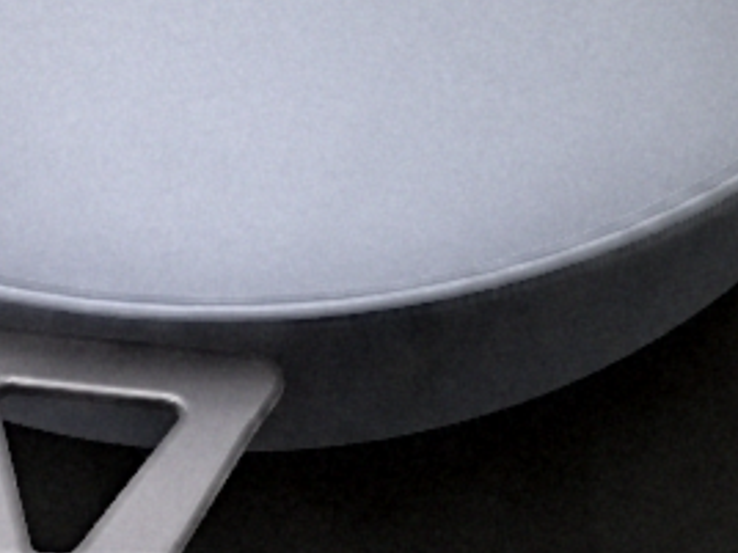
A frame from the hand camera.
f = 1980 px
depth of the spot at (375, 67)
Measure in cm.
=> 15.8
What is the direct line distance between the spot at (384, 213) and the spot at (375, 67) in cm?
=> 1.3
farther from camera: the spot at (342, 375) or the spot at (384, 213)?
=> spot at (384, 213)
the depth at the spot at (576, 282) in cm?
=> 12.1
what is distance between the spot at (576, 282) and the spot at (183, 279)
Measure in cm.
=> 3.9
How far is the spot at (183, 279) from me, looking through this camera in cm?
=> 15.0
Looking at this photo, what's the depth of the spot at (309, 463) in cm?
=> 14.6
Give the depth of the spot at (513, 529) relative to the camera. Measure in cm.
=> 14.5
